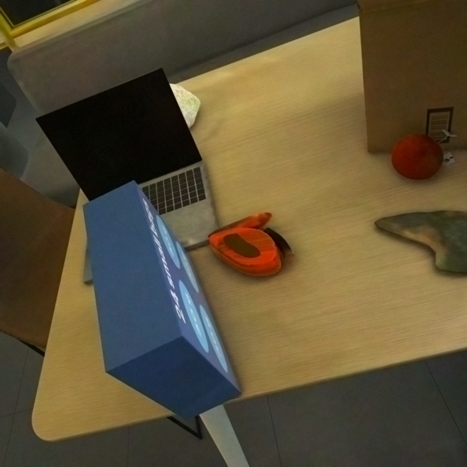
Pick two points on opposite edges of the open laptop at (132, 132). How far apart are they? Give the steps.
Physical size ≈ 27.6 cm
Edges: (63, 161), (182, 113)
Size in the image = sqrt((182 - 63)^2 + (161 - 113)^2) = 128 px
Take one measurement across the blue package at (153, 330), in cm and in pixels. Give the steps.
Physical size ≈ 32.9 cm
Edges: (102, 195), (188, 419)
Size in the image = sqrt((188 - 102)^2 + (419 - 195)^2) = 240 px
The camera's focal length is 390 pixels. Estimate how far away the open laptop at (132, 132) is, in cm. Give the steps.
Depth = focal length * physical size / size in the image = 390 * 27.6 / 128 = 84.1 cm
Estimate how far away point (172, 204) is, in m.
0.797
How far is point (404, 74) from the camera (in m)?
0.598
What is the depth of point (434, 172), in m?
0.631
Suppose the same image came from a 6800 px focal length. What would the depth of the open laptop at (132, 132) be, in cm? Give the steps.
Depth = focal length * physical size / size in the image = 6800 * 27.6 / 128 = 1466.2 cm
